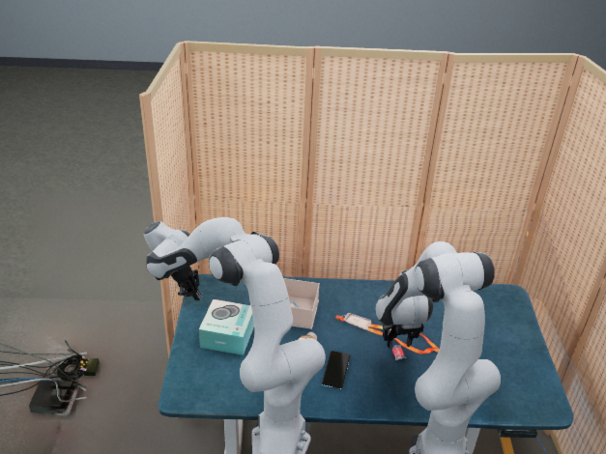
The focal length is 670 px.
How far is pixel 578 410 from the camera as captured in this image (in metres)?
2.792

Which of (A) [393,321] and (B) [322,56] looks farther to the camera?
(B) [322,56]

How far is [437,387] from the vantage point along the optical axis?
183.1 centimetres

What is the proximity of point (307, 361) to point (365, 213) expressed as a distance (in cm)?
118.0

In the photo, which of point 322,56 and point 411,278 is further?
point 322,56

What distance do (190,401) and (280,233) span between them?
998 mm

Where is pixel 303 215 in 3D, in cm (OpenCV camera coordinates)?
(0.4, -4.9, 296.4)

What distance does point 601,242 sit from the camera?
2.543 meters

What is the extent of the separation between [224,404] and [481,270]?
38.80 inches

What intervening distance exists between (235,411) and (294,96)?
3.979ft

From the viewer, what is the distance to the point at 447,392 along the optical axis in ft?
6.004

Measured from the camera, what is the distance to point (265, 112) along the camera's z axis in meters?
2.677

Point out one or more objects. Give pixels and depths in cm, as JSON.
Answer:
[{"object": "white badge", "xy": [355, 319], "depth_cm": 258.4}, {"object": "smartphone", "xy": [337, 371], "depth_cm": 236.6}]

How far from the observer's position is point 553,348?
9.652ft

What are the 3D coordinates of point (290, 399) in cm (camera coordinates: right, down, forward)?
(-3.7, 50.4, 196.3)

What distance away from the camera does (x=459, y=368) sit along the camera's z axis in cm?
181.1

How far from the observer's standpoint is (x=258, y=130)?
2726 millimetres
